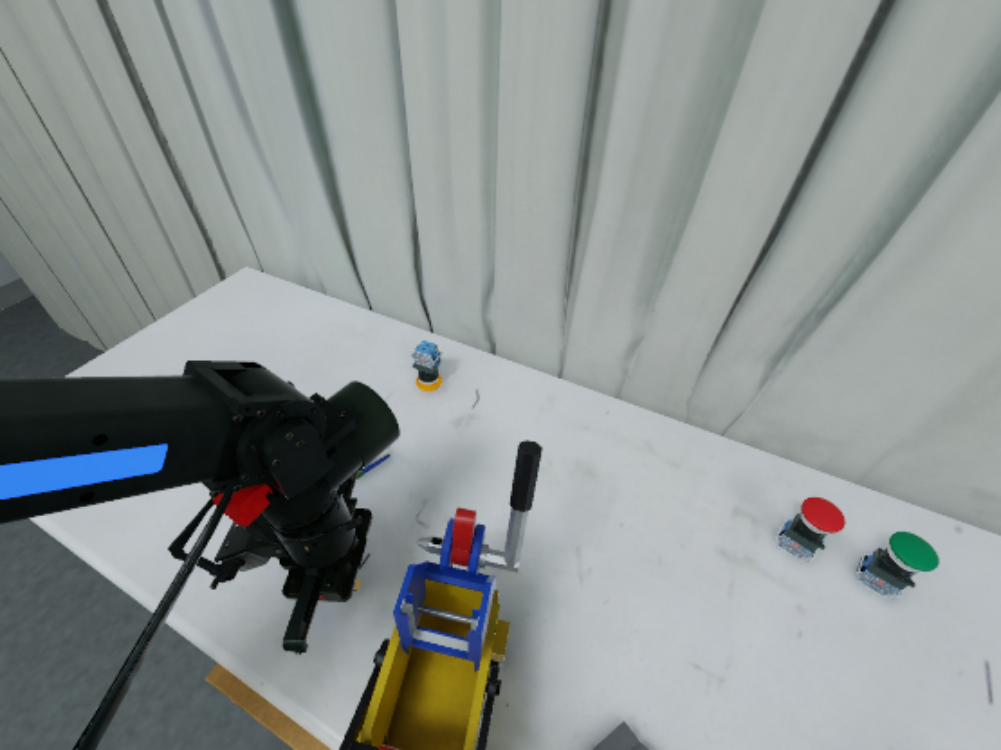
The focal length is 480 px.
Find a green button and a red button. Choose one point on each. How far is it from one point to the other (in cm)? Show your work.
Green button: pixel (890, 581), depth: about 50.7 cm
Red button: pixel (801, 539), depth: about 53.5 cm
Offset across the image: about 8.2 cm
Depth offset = 53.5 - 50.7 = 2.8 cm
Total distance = sqrt(offset across the image^2 + depth offset^2) = sqrt(8.2^2 + 2.8^2) = 8.7 cm
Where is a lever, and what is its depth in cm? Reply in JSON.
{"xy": [534, 449], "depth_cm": 36.0}
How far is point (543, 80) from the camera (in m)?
0.52
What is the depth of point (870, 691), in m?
0.46
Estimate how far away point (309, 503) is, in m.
0.35
